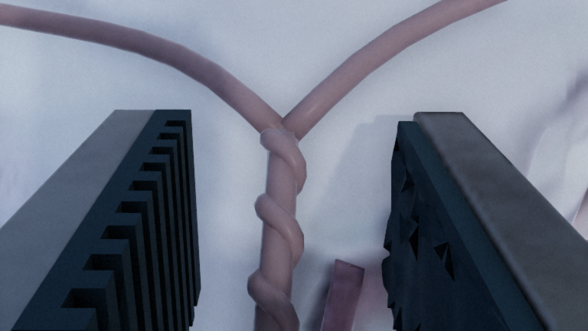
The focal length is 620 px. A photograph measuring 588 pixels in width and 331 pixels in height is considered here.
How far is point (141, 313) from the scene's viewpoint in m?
0.048

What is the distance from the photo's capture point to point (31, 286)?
0.123ft

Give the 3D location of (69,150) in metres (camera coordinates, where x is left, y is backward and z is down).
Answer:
(0.038, -0.106, -0.003)

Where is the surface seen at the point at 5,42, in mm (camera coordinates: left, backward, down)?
(56, -120, -24)

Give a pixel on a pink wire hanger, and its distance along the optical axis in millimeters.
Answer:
(286, 182), 72 millimeters

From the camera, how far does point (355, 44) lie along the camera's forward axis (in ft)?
0.297

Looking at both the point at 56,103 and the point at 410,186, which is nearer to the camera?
the point at 410,186

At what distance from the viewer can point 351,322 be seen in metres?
0.076

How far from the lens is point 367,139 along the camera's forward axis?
0.083 m

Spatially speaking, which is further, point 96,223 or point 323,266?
point 323,266

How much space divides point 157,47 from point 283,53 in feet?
0.059

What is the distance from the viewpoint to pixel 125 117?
0.223ft

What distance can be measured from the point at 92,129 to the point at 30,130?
0.019 m

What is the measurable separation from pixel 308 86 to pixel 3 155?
0.066 meters

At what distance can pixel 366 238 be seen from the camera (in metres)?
0.077

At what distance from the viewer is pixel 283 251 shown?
6.7cm

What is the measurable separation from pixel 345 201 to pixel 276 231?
0.015m

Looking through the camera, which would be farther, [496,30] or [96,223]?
[496,30]
